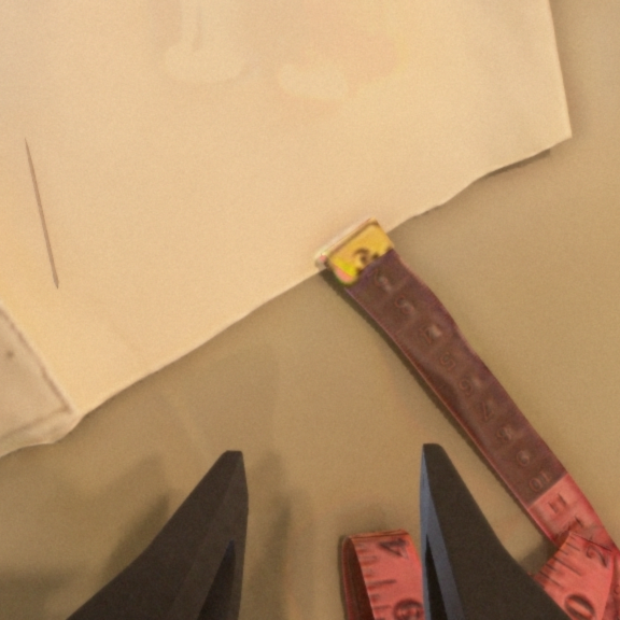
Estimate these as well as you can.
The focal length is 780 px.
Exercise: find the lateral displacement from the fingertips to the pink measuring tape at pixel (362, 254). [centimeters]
0.5 right
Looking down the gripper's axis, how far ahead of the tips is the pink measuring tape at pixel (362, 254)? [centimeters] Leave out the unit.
9.1
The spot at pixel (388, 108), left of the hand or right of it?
right
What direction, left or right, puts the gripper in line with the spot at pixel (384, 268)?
right
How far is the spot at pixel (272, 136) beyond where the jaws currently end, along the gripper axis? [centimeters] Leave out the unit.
10.6
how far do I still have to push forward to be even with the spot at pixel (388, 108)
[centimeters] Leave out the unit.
11.9
